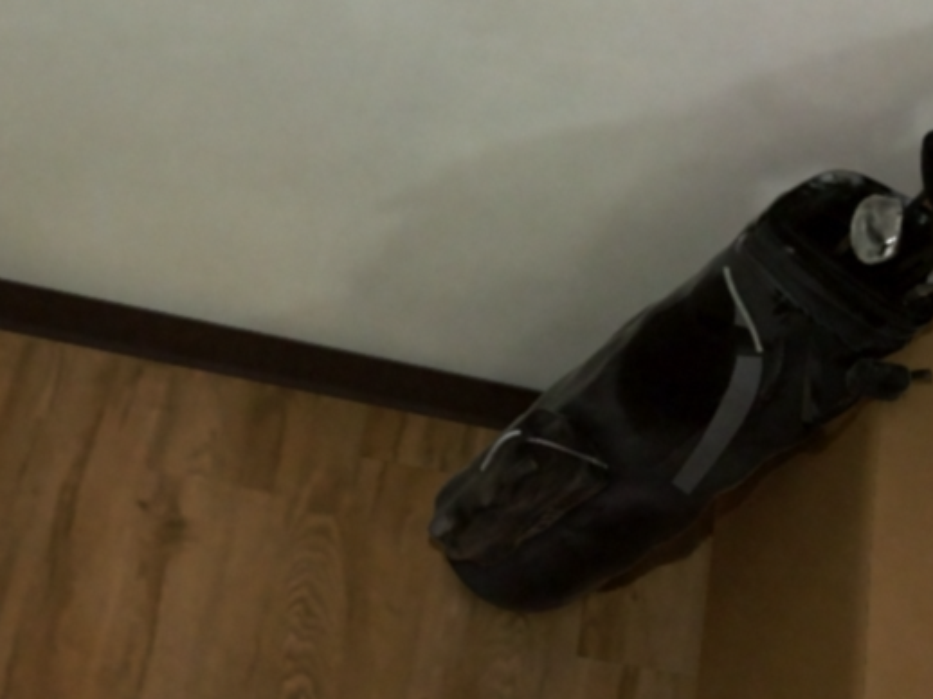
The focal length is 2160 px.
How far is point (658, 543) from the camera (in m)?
2.48
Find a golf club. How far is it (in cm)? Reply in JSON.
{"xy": [872, 213], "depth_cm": 203.3}
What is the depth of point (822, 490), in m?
2.21
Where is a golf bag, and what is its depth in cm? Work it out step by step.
Pixel: (553, 507)
Edge pixels: (637, 314), (743, 480)
Span in pixels = sqrt((743 - 637)^2 + (480 - 314)^2) = 197 px
True span: about 21.7 cm
Depth = focal length * true span / span in pixels = 2160 * 21.7 / 197 = 237.9 cm
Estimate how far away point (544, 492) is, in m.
2.39
